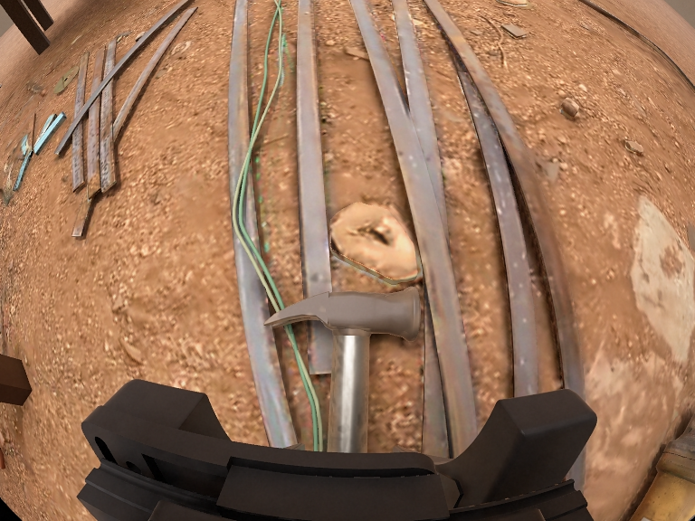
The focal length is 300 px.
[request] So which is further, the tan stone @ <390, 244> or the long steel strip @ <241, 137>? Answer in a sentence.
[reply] In terms of distance to the camera, between the tan stone @ <390, 244> and the long steel strip @ <241, 137> the larger belongs to the long steel strip.
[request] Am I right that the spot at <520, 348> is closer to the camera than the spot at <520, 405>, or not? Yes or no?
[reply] no
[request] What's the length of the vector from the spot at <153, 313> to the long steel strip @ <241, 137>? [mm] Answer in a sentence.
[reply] Going straight from the spot at <153, 313> to the long steel strip @ <241, 137> covers 152 millimetres.
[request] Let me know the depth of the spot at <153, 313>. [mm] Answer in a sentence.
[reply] The spot at <153, 313> has a depth from the camera of 192 millimetres.
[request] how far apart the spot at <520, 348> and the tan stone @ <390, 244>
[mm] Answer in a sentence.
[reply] The distance from the spot at <520, 348> to the tan stone @ <390, 244> is 110 millimetres.
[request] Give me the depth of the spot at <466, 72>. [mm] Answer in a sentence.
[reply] From the lens, the spot at <466, 72> is about 239 millimetres away.
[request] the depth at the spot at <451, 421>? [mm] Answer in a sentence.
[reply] Along the camera's viewing axis, the spot at <451, 421> is 156 millimetres out.
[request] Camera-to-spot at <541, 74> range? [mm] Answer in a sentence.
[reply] The camera depth at the spot at <541, 74> is 247 millimetres.
